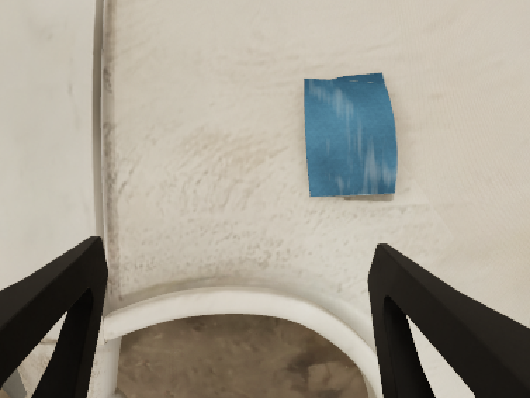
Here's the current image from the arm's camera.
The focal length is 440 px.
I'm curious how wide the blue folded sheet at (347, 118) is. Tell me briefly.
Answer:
The blue folded sheet: about 5.5 cm.
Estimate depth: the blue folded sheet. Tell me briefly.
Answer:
The blue folded sheet sits about 24.9 cm away.
